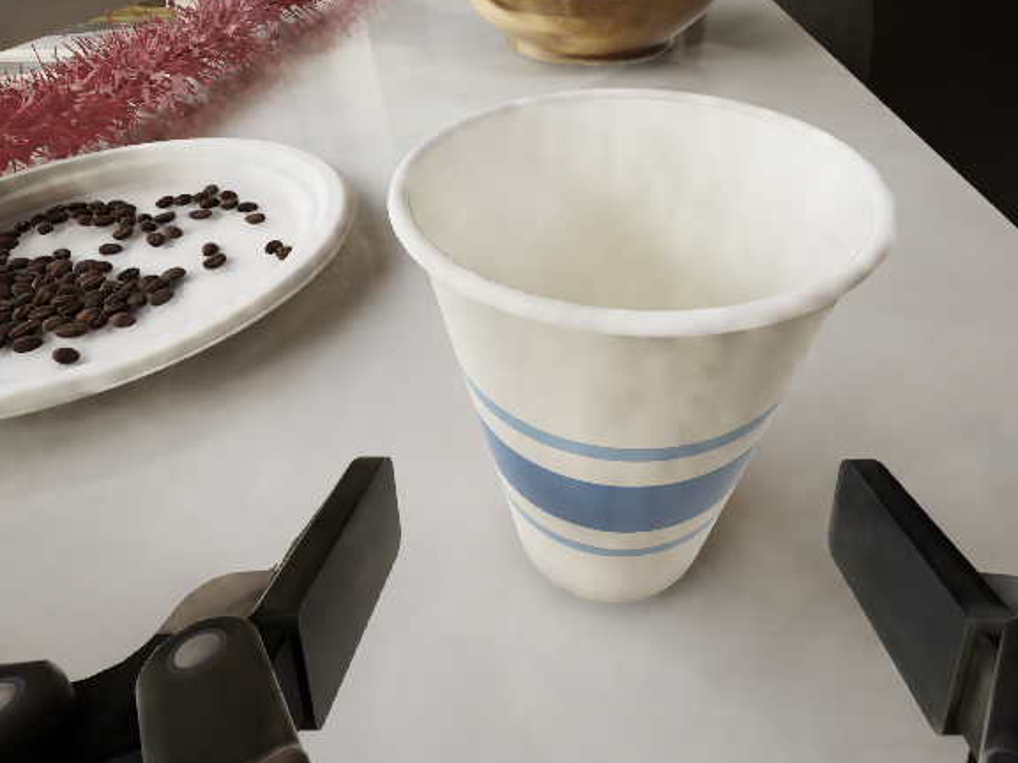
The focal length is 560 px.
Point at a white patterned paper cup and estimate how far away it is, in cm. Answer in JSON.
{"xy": [661, 271], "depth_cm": 16.0}
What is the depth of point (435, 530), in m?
0.17
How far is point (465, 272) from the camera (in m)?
0.08
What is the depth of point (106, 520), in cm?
17.5
